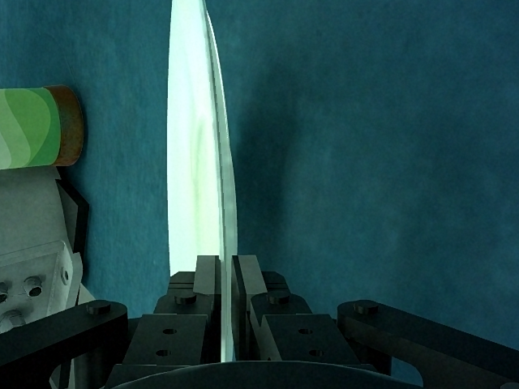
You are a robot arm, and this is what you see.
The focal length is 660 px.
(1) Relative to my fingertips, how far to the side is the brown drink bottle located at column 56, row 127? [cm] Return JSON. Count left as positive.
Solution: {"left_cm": 12.6}
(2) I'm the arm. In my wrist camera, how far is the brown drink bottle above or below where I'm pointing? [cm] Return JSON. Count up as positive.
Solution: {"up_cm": 1.8}
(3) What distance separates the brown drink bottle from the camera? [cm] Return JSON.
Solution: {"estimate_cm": 52.9}
